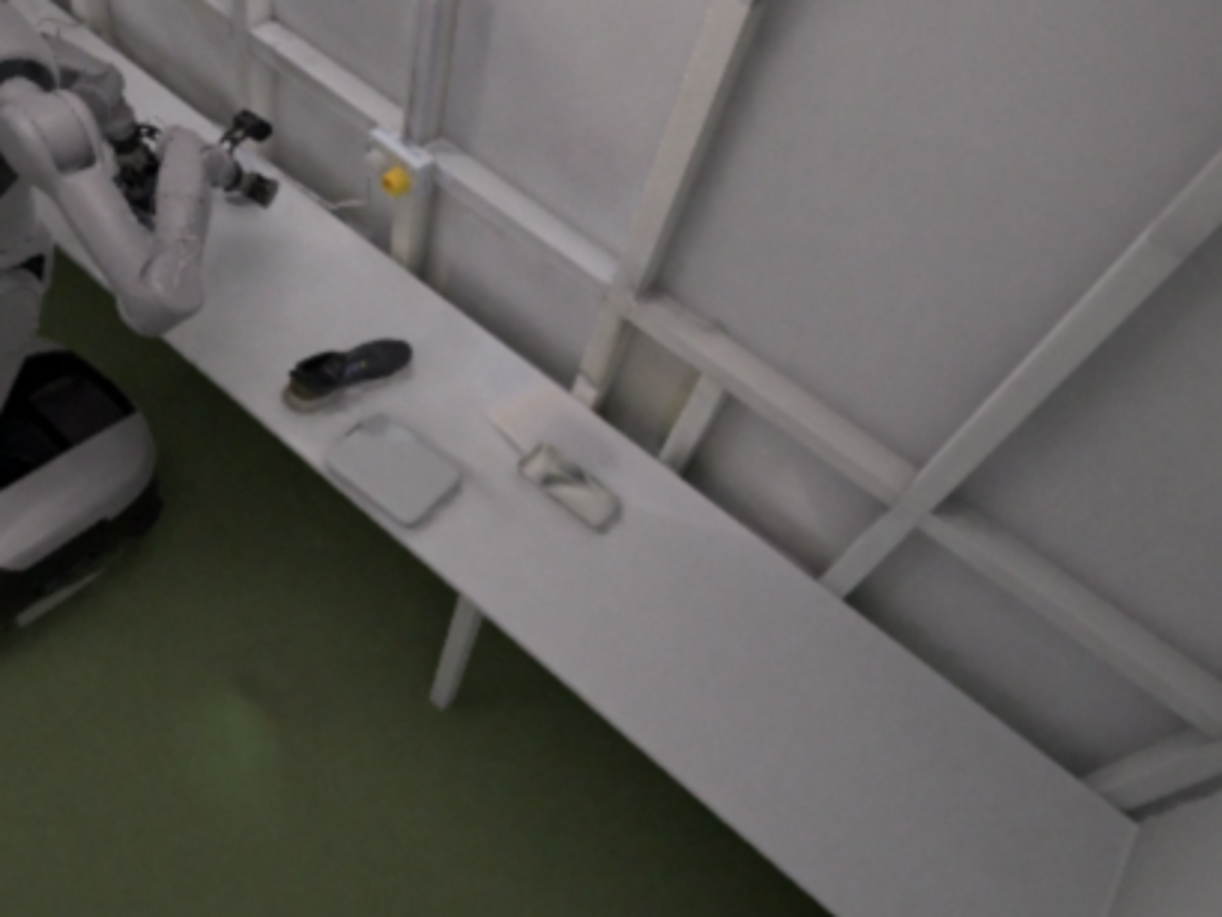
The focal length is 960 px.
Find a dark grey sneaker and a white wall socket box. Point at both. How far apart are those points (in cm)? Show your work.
Dark grey sneaker: at (336, 374), depth ≈ 186.8 cm
White wall socket box: at (419, 177), depth ≈ 188.8 cm
Gap in the image plane ≈ 41.9 cm
Depth gap = 188.8 - 186.8 = 2.0 cm
Distance = sqrt(gap in the image plane^2 + depth gap^2) = sqrt(41.9^2 + 2.0^2) = 41.9 cm
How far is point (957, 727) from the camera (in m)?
1.741
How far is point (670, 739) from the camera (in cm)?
163.0
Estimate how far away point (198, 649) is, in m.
2.325
